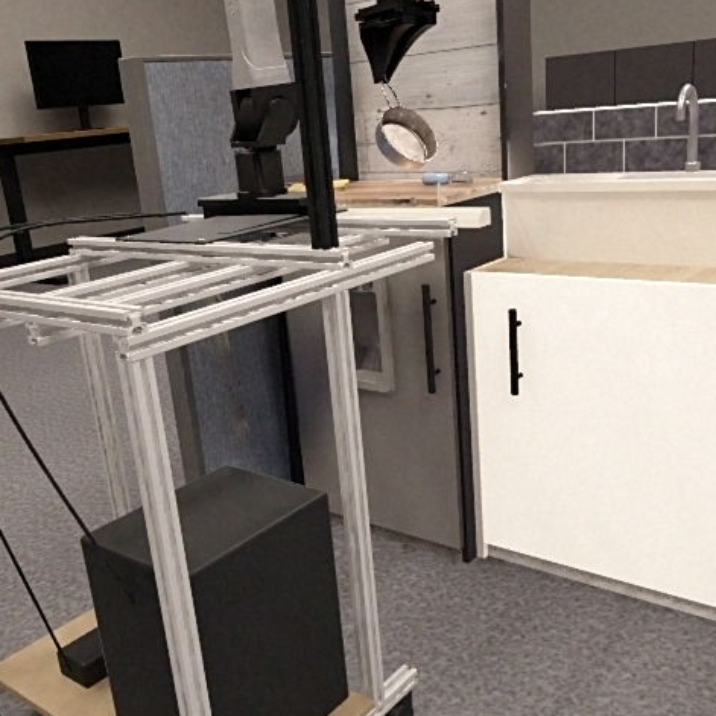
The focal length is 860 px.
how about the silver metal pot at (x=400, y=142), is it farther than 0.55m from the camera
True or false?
True.
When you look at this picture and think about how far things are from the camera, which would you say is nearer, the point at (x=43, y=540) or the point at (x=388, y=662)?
The point at (x=388, y=662).
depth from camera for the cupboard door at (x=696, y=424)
1.13m.
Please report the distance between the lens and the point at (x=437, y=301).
1.29m.
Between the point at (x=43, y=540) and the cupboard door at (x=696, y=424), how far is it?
1.18m.
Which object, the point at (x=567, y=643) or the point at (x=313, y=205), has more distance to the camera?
The point at (x=567, y=643).
